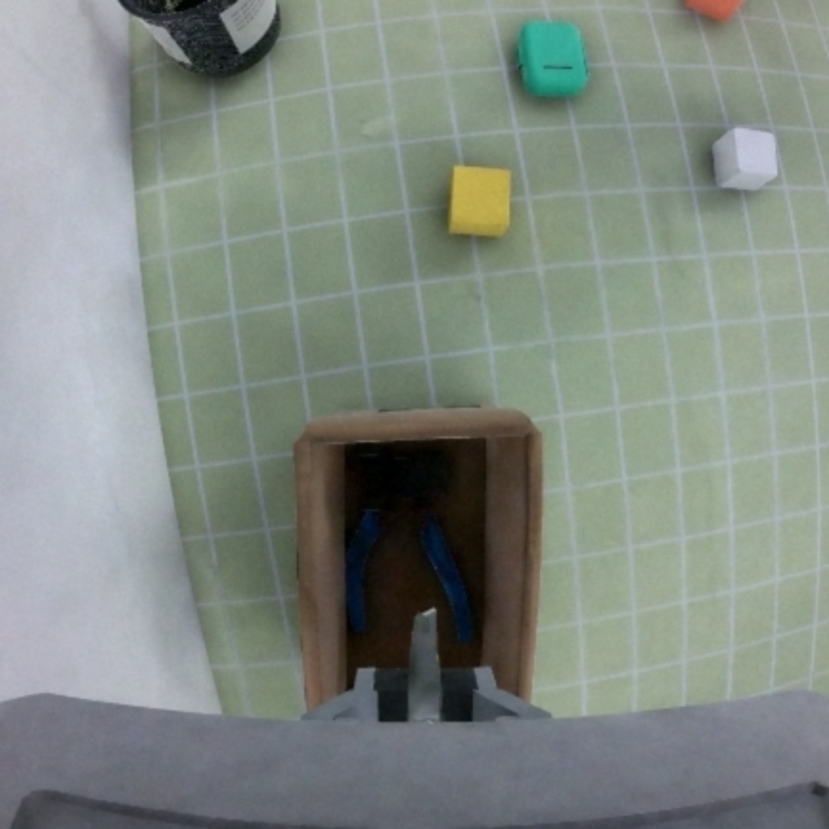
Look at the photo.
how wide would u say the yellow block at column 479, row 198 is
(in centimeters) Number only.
3.4
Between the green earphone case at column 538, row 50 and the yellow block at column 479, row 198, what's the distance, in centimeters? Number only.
11.8
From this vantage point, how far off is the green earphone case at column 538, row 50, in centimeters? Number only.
35.4
